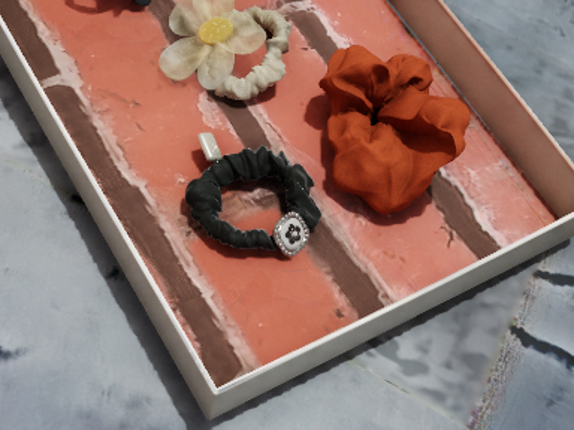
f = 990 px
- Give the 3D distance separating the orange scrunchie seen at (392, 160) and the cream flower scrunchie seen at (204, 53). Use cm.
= 12.9
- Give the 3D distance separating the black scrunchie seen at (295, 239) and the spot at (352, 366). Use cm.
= 7.1
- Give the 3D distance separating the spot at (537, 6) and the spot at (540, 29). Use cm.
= 1.9
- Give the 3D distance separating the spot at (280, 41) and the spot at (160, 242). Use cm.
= 13.6
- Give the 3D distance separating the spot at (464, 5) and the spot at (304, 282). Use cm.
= 24.5
